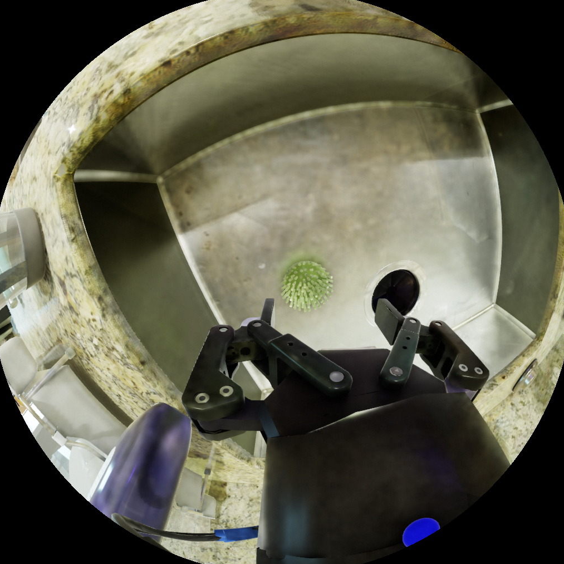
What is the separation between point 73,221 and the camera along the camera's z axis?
0.087 meters

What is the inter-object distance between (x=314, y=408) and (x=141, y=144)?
21.4 centimetres

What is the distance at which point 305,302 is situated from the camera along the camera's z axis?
244 mm

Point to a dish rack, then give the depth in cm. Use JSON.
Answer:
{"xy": [101, 417], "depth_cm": 12.2}

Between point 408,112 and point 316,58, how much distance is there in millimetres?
179

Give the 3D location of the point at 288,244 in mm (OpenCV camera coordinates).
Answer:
(7, -46, 241)

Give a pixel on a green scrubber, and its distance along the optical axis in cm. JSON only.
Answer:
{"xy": [308, 275], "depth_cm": 22.8}

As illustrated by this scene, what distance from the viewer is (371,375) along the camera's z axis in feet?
0.238

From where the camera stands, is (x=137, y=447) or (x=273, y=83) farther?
(x=273, y=83)

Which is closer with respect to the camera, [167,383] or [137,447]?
[137,447]

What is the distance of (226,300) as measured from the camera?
268mm

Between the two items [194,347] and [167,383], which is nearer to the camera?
[167,383]

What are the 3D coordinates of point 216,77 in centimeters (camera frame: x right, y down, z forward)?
(-4.2, -13.2, 7.7)

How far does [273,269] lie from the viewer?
0.830 ft

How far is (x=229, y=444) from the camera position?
0.592ft

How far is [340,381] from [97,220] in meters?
0.198

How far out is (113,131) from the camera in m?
0.075

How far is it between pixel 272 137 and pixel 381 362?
0.237 m

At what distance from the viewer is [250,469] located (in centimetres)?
19.9
